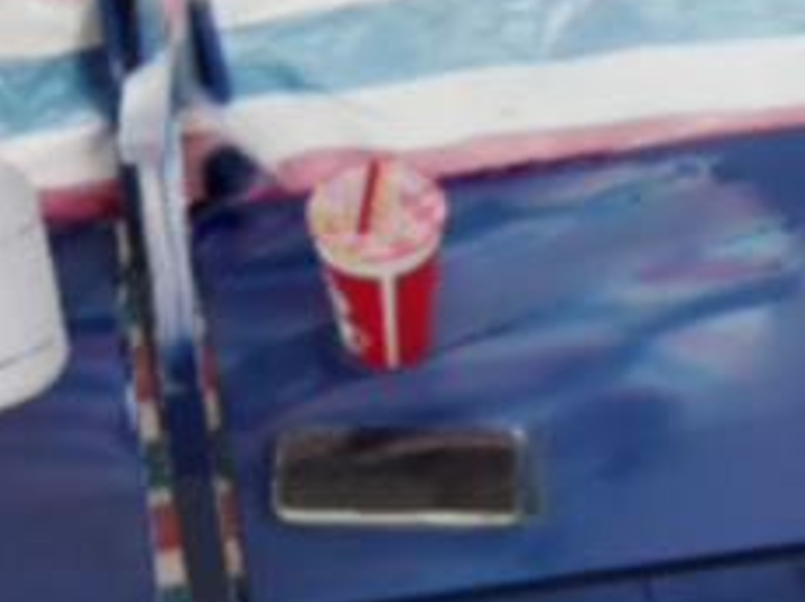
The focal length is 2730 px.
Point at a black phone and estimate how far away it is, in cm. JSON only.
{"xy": [428, 460], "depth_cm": 189.4}
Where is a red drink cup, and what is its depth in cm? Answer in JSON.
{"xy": [358, 211], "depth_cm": 185.9}
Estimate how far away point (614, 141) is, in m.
2.072
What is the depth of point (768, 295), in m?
1.963
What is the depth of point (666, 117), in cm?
206.3
